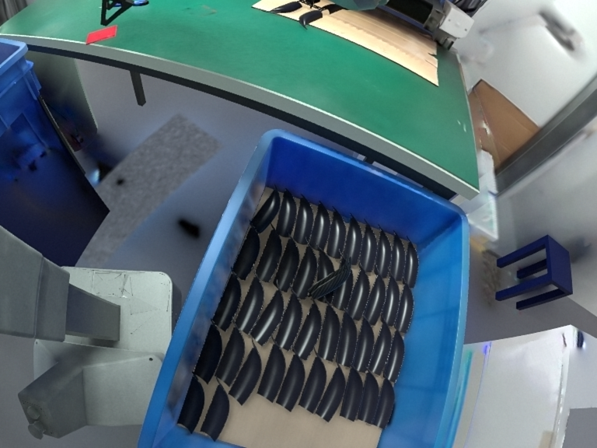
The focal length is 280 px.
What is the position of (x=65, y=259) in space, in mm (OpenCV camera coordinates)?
(-1018, 155, 931)

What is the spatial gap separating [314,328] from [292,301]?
0.209 ft

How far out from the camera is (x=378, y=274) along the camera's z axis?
54.3 cm

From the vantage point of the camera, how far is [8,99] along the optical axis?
1.314 ft

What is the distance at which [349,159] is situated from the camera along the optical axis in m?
0.47

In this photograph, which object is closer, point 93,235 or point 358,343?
point 358,343

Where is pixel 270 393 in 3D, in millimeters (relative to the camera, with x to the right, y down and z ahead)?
(-48, 286, 417)

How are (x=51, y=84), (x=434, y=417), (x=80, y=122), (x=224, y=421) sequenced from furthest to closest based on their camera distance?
(x=80, y=122) > (x=51, y=84) > (x=224, y=421) > (x=434, y=417)

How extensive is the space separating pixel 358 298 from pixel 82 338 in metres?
0.91

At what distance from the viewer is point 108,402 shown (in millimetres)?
515

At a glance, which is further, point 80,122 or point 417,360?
point 80,122

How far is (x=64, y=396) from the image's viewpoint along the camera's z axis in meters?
0.39

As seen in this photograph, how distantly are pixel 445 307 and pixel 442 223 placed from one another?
0.575 feet

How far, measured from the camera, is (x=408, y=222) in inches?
21.77

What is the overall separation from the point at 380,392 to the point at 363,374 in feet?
0.16

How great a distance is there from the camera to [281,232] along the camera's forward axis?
54.7cm

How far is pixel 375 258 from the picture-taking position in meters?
0.56
